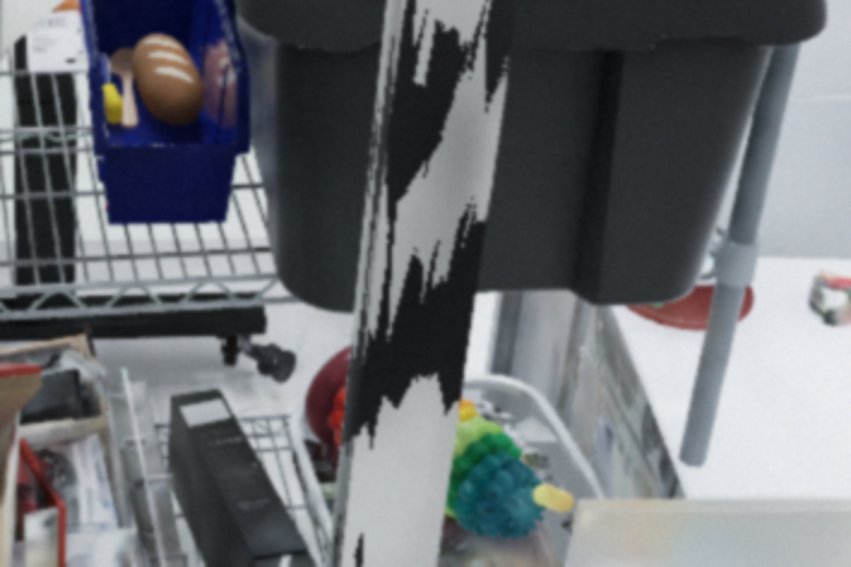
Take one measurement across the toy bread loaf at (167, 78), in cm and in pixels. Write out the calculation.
Real size: about 5.6 cm
Edges: (139, 93), (194, 66)
Apparent size = sqrt((194 - 139)^2 + (93 - 66)^2) = 61 px
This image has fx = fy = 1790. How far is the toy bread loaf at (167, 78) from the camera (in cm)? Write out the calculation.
Distance from the camera = focal length * real size / apparent size = 1790 * 5.6 / 61 = 164.3 cm
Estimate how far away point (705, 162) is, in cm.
137.7
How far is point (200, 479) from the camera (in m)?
1.988
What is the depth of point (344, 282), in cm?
139.4
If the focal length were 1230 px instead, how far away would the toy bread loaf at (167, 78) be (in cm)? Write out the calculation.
Distance from the camera = focal length * real size / apparent size = 1230 * 5.6 / 61 = 112.9 cm
